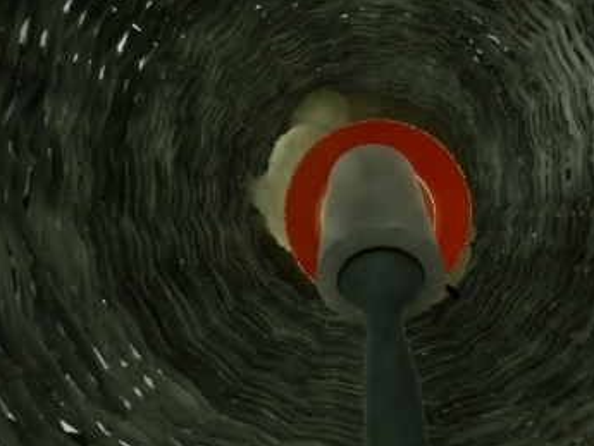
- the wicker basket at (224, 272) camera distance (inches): 9
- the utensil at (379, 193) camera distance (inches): 7
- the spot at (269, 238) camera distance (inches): 12
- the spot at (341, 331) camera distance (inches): 10
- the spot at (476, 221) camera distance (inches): 10
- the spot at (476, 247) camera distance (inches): 10
